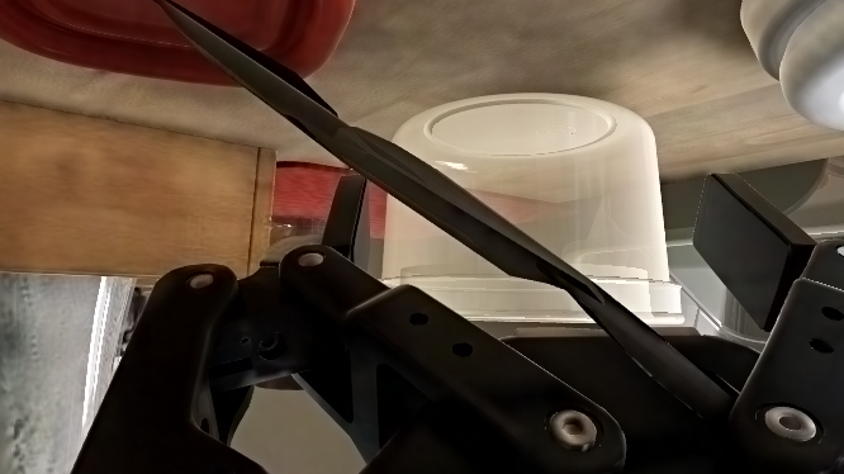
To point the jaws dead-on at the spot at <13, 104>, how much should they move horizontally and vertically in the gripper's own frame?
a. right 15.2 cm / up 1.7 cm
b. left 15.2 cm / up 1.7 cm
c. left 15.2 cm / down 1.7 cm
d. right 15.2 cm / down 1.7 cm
b
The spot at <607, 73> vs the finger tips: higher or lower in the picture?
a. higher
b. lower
a
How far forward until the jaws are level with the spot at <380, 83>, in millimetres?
9 mm.
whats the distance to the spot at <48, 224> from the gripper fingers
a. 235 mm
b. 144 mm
b
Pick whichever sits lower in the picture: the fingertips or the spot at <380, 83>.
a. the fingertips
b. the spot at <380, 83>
a
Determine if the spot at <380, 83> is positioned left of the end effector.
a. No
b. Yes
b
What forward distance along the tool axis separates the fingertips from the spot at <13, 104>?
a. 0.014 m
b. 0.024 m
b
